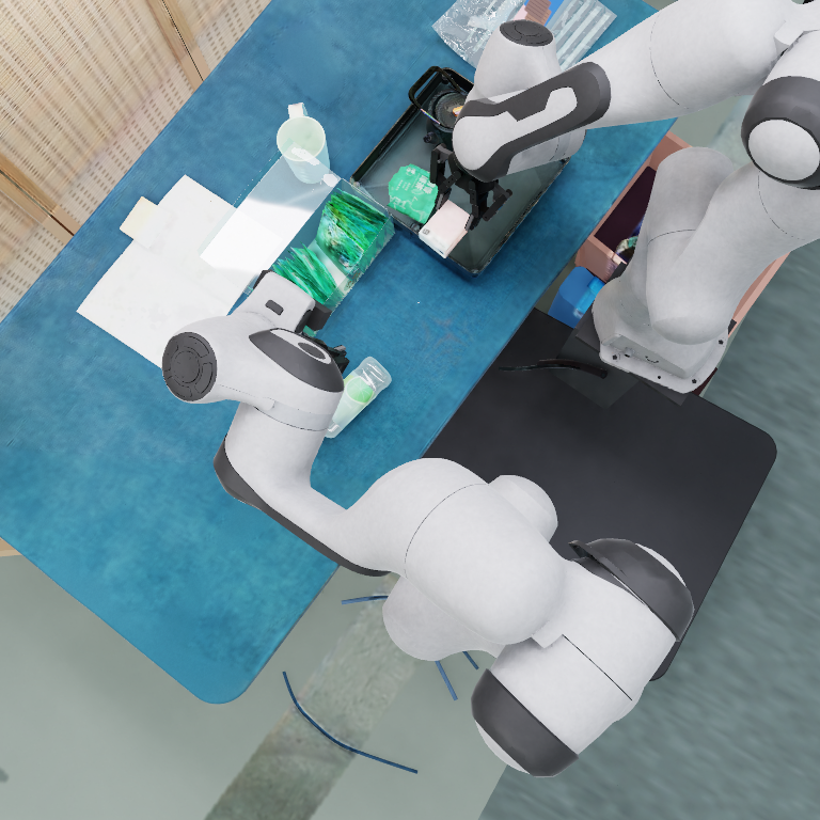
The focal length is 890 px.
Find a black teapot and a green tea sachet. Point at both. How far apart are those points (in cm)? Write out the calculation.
Black teapot: at (435, 139), depth ≈ 150.1 cm
Green tea sachet: at (404, 191), depth ≈ 151.8 cm
Difference in the image plane ≈ 9.9 cm
Depth difference = 151.8 - 150.1 = 1.7 cm
Distance = sqrt(difference in the image plane^2 + depth difference^2) = sqrt(9.9^2 + 1.7^2) = 10.0 cm
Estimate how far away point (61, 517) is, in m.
1.453
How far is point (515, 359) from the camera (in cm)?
204.3
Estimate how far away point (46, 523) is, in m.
1.452
